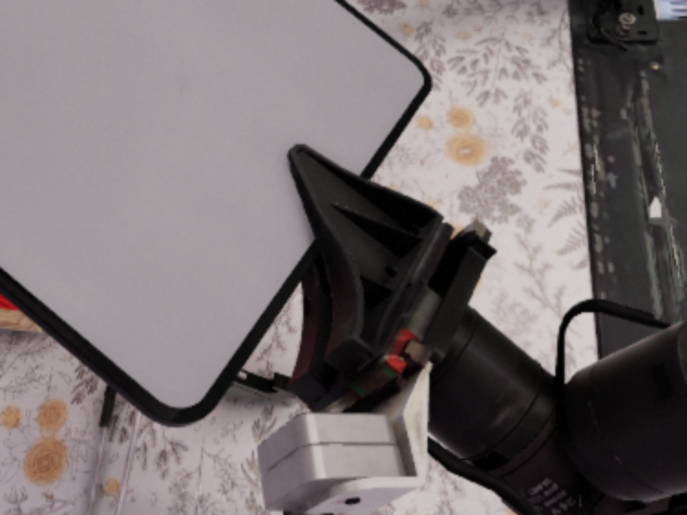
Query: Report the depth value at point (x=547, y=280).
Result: about 29.5 in
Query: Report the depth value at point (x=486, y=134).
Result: about 32.7 in
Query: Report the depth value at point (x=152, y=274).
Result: about 12.1 in
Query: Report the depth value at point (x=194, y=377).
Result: about 11.6 in
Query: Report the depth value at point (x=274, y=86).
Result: about 16.0 in
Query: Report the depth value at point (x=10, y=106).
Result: about 12.2 in
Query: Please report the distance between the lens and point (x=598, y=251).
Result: about 30.1 in
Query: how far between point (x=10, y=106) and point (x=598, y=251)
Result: about 23.3 in
